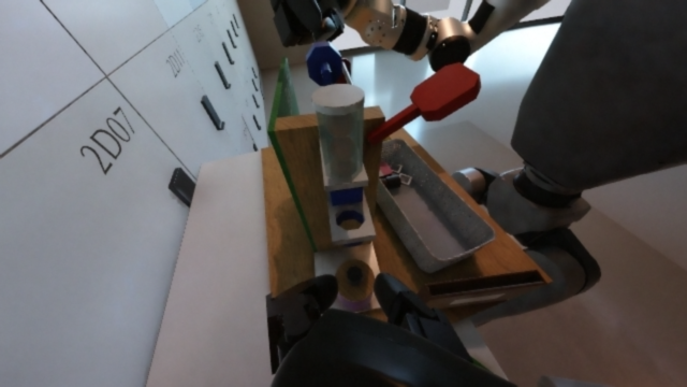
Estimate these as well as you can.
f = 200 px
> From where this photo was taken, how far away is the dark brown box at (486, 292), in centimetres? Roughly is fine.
22 centimetres
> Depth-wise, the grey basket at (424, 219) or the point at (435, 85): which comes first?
the point at (435, 85)
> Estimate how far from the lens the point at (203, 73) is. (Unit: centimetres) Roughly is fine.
71 centimetres
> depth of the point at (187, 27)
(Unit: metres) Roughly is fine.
0.68 metres
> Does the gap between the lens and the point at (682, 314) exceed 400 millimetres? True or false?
true
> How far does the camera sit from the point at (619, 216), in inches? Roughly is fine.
46 inches
